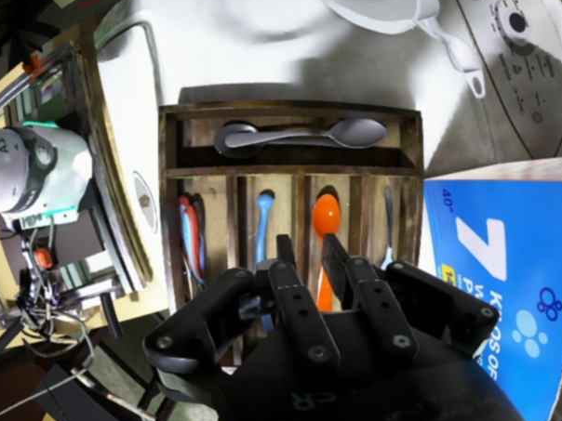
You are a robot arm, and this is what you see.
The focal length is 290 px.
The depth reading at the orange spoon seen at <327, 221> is 333 mm.
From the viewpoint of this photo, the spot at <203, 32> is 309 mm away.
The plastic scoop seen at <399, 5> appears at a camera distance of 324 mm.
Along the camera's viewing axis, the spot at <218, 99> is 320 mm out.
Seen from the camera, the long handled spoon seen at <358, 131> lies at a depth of 328 mm.
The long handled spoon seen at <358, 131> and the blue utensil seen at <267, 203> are 139 mm apart.
